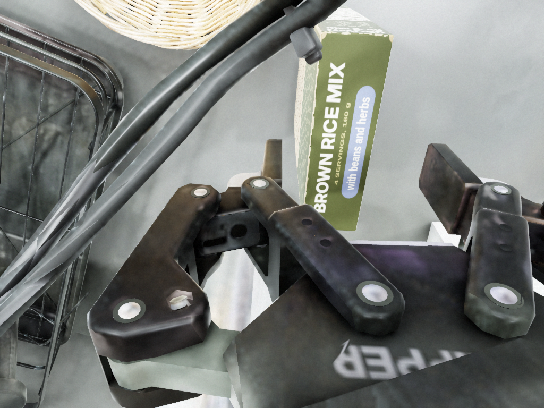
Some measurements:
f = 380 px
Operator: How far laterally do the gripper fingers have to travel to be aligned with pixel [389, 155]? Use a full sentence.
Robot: The left/right displacement of pixel [389, 155] relative to the tool tip is 7.8 cm to the right.
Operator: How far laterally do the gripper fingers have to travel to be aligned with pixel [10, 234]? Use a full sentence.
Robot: The left/right displacement of pixel [10, 234] relative to the tool tip is 33.4 cm to the left.
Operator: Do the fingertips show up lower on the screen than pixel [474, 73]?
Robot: Yes.
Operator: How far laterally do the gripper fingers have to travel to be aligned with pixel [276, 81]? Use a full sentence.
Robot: The left/right displacement of pixel [276, 81] relative to the tool tip is 3.6 cm to the left.
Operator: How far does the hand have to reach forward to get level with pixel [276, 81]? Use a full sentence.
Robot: Along the gripper's pointing direction, pixel [276, 81] lies ahead of the fingertips by 19.3 cm.
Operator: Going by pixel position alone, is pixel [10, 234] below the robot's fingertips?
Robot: Yes.
